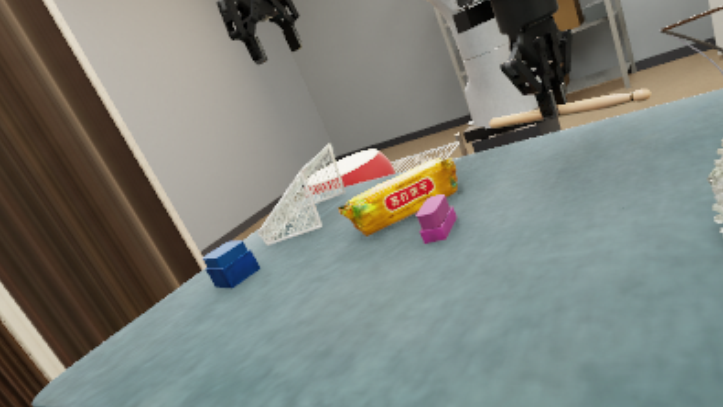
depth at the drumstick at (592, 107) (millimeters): 636
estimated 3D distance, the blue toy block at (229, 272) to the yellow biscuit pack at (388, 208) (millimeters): 283
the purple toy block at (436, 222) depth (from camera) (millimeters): 622
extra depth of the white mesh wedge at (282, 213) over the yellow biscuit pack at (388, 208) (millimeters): 313
